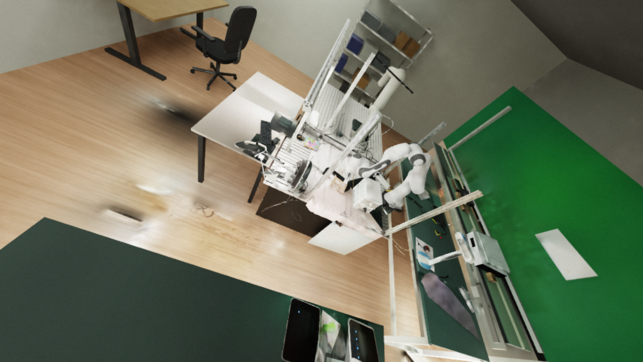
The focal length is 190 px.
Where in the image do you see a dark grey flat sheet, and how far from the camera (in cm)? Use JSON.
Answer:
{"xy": [280, 130], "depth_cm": 182.1}

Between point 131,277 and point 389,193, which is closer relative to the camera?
point 131,277

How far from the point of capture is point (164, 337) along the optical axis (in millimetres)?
783

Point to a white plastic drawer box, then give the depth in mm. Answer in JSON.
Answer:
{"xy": [365, 198], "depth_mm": 1587}

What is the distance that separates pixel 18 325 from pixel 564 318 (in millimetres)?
2761

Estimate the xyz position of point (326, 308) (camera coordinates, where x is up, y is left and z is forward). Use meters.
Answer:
(-0.750, -0.028, 1.128)

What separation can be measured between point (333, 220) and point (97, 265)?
1.341 m

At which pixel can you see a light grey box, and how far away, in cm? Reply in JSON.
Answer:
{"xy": [474, 242], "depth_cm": 165.7}

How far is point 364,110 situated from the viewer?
9.331 ft

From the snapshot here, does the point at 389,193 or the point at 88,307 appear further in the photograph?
the point at 389,193

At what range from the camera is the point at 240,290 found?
3.240 feet

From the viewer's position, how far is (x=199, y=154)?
1.647 metres

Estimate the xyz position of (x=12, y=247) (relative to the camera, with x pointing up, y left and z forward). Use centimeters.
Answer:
(-25.7, 118.5, 73.5)

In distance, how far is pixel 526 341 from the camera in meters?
1.338

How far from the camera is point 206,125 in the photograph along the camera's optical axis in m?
1.468

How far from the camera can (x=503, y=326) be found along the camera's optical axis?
1.317 metres

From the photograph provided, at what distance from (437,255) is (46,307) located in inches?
96.45

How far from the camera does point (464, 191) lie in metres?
2.072

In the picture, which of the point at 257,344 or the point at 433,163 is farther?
the point at 433,163

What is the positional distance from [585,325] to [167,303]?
2.386 meters
